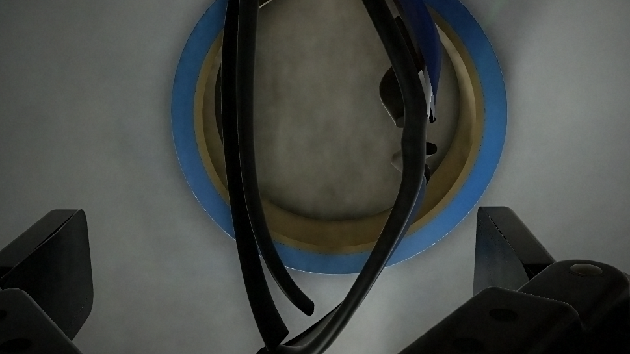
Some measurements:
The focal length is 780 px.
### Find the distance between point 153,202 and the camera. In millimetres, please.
258 millimetres

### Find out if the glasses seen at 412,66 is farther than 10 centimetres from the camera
yes

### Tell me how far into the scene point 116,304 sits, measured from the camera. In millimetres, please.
267 millimetres

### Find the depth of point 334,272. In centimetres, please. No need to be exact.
23 centimetres

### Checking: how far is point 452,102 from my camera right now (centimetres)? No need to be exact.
25 centimetres

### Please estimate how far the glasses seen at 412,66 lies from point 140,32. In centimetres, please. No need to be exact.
10 centimetres

